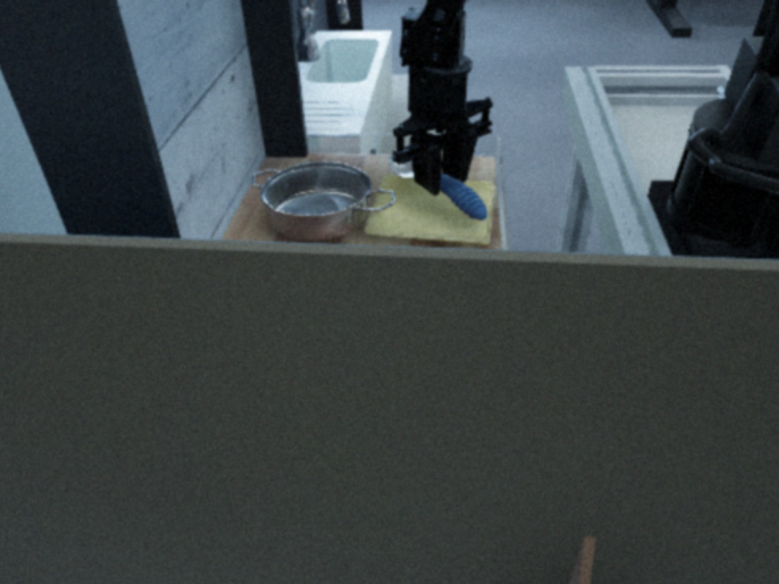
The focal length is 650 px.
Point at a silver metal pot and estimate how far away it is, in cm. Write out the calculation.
Pixel: (295, 189)
Edges: (268, 209), (376, 190)
Apparent size = sqrt((376 - 268)**2 + (209 - 190)**2) = 110 px
Physical size ~ 9.7 cm
Depth = focal length * physical size / apparent size = 650 * 9.7 / 110 = 57.3 cm
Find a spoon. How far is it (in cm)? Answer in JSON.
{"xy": [460, 192], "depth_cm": 54.7}
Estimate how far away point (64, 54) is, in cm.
30.5
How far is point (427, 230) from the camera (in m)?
0.557
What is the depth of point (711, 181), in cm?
50.3
